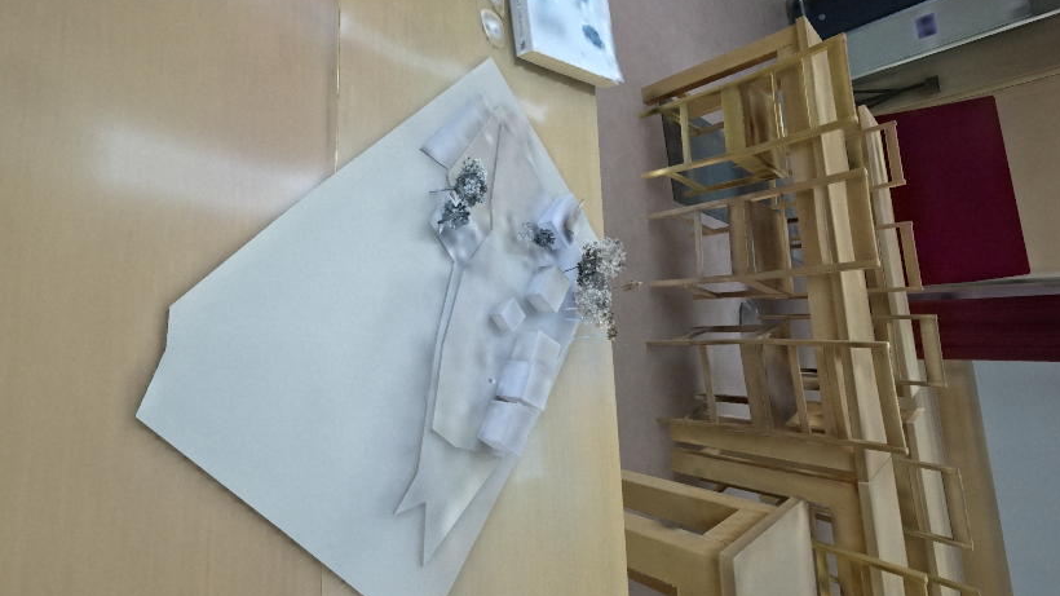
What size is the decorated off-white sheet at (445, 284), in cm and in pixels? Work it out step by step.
Physical span ≈ 49.4 cm
Opposite edges: (263, 516), (548, 155)
Span in the image = √((548 - 263)² + (516 - 155)²) = 460 px
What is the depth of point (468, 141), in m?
0.54
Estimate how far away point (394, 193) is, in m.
0.47
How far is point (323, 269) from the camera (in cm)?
40.6
